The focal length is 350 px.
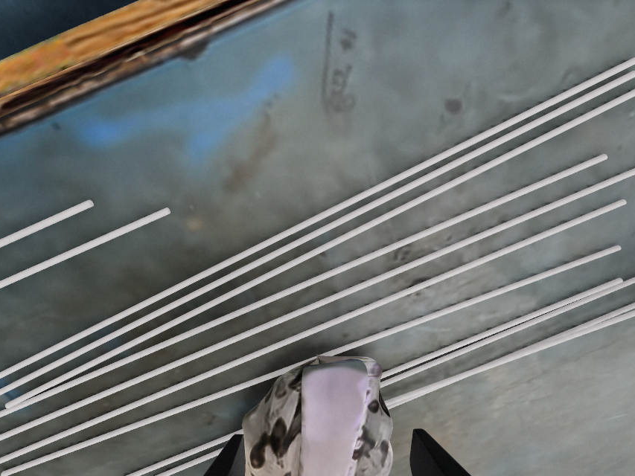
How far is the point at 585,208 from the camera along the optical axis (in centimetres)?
16.0

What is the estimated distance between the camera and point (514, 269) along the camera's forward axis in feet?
0.55

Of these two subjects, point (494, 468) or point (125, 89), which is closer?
point (125, 89)

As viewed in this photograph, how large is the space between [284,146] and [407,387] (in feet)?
0.48

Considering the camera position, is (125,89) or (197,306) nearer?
(125,89)

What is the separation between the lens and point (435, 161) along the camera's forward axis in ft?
0.43

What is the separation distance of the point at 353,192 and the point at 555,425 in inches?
8.85

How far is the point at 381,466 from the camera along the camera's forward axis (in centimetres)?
15.7

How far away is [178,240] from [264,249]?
0.03m

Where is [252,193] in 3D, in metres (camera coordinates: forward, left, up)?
(0.127, 0.024, 0.016)

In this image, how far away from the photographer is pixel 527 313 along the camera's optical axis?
0.602 feet

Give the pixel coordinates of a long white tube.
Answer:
[554,205]

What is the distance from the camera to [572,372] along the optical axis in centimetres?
21.4

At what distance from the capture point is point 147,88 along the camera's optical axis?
0.348 ft

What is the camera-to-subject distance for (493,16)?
116 mm

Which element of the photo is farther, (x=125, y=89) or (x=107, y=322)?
(x=107, y=322)

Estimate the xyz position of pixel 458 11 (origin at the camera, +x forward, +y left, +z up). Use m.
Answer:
(0.114, -0.045, 0.072)
